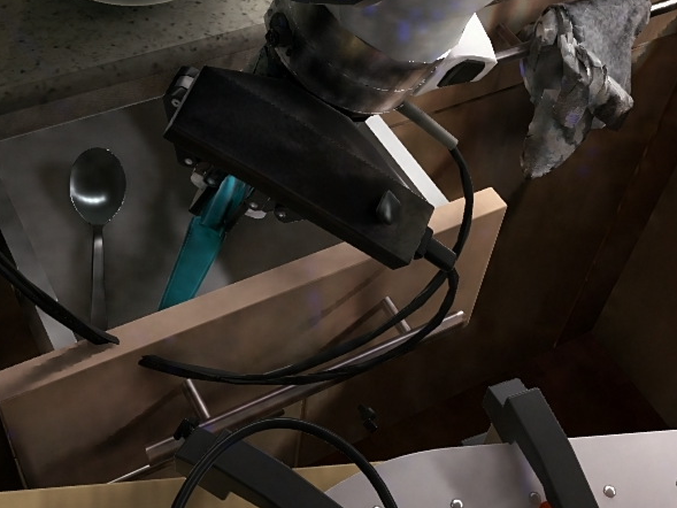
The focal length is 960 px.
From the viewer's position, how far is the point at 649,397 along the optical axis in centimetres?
135.3

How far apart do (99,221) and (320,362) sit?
21.8 centimetres

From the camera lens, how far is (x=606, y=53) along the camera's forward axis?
0.791 meters

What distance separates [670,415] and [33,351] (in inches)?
35.55

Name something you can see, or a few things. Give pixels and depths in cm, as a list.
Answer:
- grey cloth (556, 86): 85.6 cm
- metal spoon (104, 182): 68.6 cm

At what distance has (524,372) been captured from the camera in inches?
59.06

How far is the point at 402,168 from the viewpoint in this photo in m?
0.620

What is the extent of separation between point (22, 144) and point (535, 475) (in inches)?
17.48

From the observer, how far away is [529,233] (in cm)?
108.6

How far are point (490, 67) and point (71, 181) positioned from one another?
31.1 centimetres

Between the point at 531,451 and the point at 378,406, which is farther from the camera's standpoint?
the point at 378,406

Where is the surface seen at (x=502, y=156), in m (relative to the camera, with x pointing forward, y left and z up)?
(0.935, -0.161, 0.095)

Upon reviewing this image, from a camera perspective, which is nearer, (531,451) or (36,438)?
(531,451)

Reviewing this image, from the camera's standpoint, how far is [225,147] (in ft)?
1.462

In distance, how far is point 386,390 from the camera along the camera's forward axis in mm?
1201

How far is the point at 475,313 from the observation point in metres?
1.168

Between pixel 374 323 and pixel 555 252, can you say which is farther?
pixel 555 252

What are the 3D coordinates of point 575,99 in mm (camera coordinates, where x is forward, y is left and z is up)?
(758, -189, 123)
